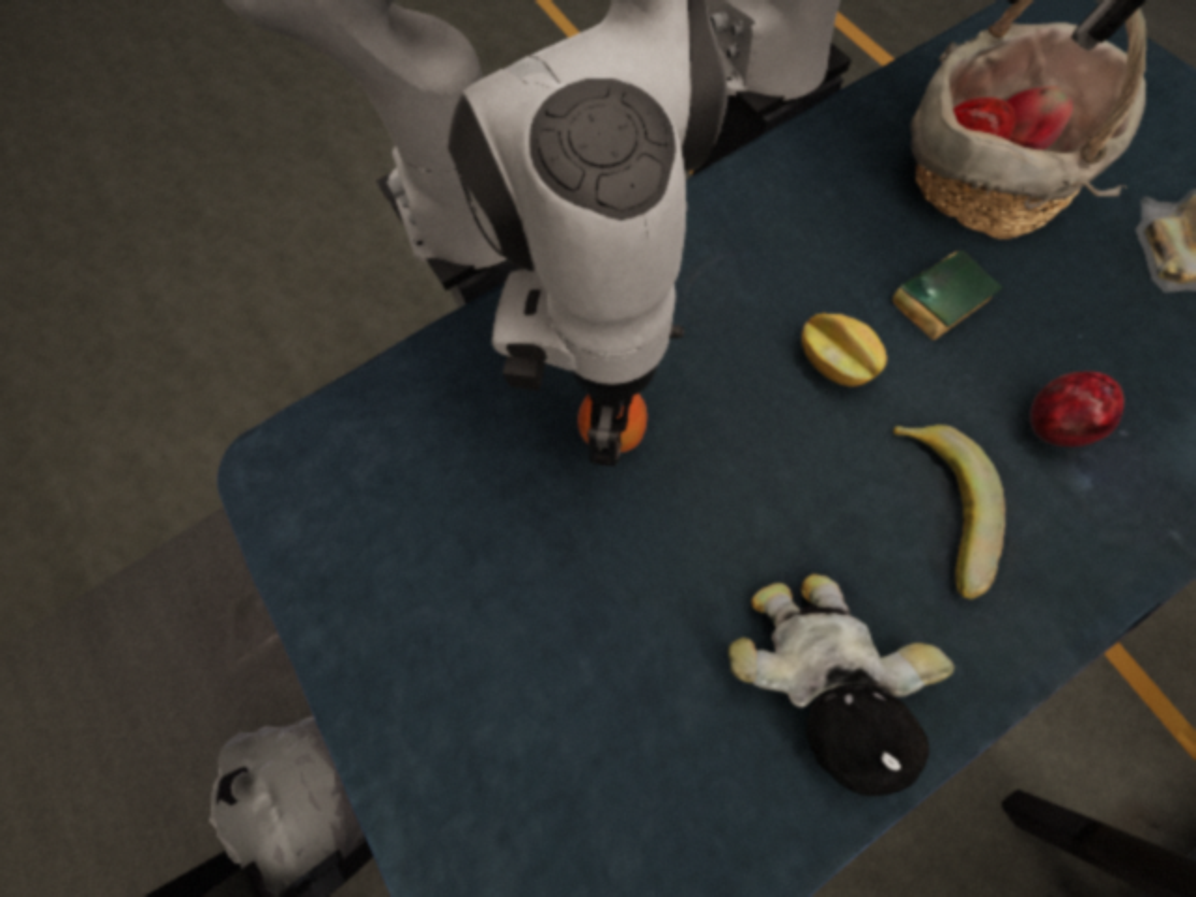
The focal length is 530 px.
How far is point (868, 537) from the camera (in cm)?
56.8
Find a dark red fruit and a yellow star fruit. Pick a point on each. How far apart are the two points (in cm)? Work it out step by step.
Dark red fruit: pixel (1094, 402), depth: about 52.7 cm
Yellow star fruit: pixel (853, 365), depth: about 57.9 cm
Gap across the image: about 21.8 cm
Depth gap = 57.9 - 52.7 = 5.2 cm
Distance = sqrt(gap across the image^2 + depth gap^2) = sqrt(21.8^2 + 5.2^2) = 22.4 cm
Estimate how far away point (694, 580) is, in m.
0.563
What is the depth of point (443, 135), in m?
0.524
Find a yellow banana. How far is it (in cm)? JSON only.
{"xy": [982, 535], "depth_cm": 53.1}
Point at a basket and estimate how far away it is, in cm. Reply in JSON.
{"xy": [1011, 56], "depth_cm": 64.2}
